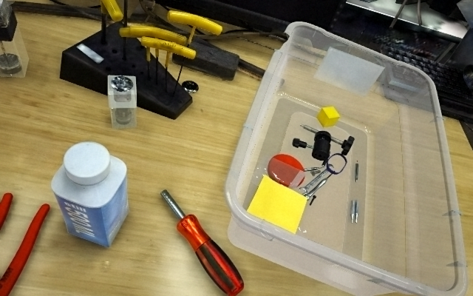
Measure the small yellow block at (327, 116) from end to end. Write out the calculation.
Physical size ≈ 3.6 cm
Edges: (320, 122), (336, 111)
Apparent size = √((336 − 320)² + (122 − 111)²) = 19 px
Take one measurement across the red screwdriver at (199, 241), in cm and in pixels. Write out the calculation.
Physical size ≈ 16.1 cm
Edges: (162, 191), (238, 292)
Apparent size = √((238 − 162)² + (292 − 191)²) = 126 px
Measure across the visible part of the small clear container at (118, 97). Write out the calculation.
Physical size ≈ 3.7 cm
Edges: (108, 102), (136, 102)
Apparent size = 136 − 108 = 28 px
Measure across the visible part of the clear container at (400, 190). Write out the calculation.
Physical size ≈ 27.8 cm
Edges: (244, 123), (462, 212)
Apparent size = √((462 − 244)² + (212 − 123)²) = 235 px
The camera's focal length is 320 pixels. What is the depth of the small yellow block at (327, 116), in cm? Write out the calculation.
Depth = focal length × physical size ÷ apparent size = 320 × 3.6 ÷ 19 = 60.6 cm
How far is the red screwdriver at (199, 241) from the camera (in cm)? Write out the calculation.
Depth = focal length × physical size ÷ apparent size = 320 × 16.1 ÷ 126 = 40.9 cm
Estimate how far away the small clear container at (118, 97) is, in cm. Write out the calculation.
Depth = focal length × physical size ÷ apparent size = 320 × 3.7 ÷ 28 = 42.3 cm
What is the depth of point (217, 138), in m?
0.531
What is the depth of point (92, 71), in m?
0.502
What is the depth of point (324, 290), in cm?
42.6
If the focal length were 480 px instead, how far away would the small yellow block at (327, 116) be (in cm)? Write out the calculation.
Depth = focal length × physical size ÷ apparent size = 480 × 3.6 ÷ 19 = 90.9 cm
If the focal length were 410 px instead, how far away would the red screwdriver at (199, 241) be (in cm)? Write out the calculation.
Depth = focal length × physical size ÷ apparent size = 410 × 16.1 ÷ 126 = 52.4 cm
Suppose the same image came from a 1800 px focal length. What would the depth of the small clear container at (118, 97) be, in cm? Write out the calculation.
Depth = focal length × physical size ÷ apparent size = 1800 × 3.7 ÷ 28 = 237.9 cm
